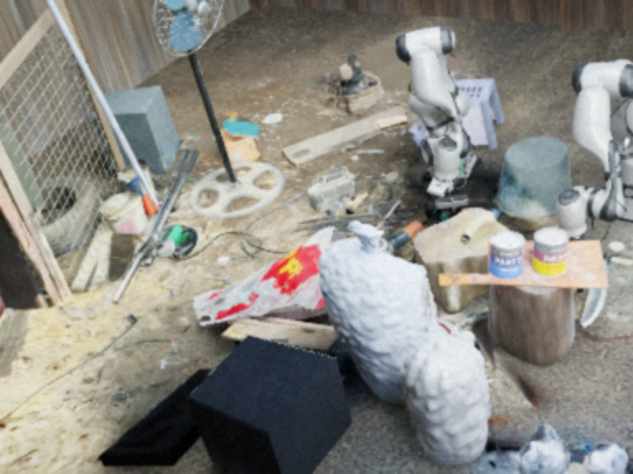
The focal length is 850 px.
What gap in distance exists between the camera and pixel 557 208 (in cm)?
272.7

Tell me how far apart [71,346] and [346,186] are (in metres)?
1.27

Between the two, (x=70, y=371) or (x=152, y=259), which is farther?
(x=152, y=259)

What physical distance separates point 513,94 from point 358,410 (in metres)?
2.06

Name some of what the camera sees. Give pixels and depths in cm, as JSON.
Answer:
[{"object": "pale wooden knife handle", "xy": [482, 219], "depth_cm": 295.7}, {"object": "log", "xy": [533, 318], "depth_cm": 255.4}, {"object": "sack", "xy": [396, 318], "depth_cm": 242.9}, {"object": "large grey container", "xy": [521, 180], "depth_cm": 322.9}]

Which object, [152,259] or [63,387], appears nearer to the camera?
[63,387]

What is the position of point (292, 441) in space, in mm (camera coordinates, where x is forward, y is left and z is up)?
(2352, 66, -565)

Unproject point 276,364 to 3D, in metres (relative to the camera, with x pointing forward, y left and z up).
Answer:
(2.462, 0.117, -0.368)

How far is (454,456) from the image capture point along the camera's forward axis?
93.64 inches

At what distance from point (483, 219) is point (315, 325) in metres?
0.68

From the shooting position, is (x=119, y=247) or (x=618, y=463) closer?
(x=618, y=463)

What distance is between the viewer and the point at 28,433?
110.83 inches

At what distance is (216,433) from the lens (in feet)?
8.01

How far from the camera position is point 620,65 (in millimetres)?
2698

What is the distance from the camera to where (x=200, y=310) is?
10.236 feet

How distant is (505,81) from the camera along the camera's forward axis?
4.21m

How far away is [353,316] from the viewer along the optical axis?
2.45 m

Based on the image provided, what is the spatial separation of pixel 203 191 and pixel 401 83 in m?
1.24
